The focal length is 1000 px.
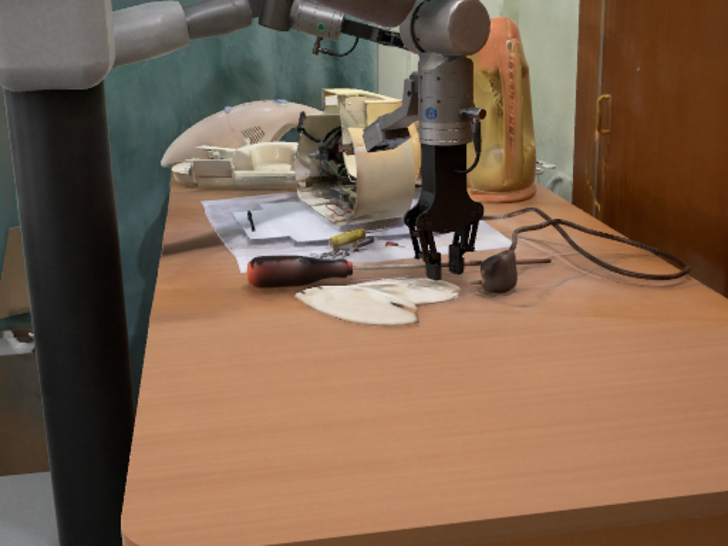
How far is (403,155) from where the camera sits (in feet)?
4.272

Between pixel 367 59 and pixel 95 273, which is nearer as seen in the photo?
pixel 95 273

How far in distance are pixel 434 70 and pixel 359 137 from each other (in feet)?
0.953

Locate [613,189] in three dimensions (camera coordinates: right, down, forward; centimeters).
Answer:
(35.9, -12.0, 144.6)

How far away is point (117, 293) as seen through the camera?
4.607ft

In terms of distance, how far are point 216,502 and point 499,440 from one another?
21.6 cm

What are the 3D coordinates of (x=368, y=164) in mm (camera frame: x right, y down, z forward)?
(6, -138, 1275)

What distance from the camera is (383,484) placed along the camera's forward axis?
687 mm

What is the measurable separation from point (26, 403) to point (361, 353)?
1.176m

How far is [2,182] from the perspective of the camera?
6.305ft

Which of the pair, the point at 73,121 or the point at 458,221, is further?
the point at 73,121

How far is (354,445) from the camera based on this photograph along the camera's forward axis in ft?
2.437

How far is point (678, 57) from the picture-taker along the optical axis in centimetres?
122.7

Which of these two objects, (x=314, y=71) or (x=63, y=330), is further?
(x=314, y=71)

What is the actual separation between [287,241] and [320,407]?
20.37 inches

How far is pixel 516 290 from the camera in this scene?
3.563 ft

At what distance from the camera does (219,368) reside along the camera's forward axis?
2.927 ft
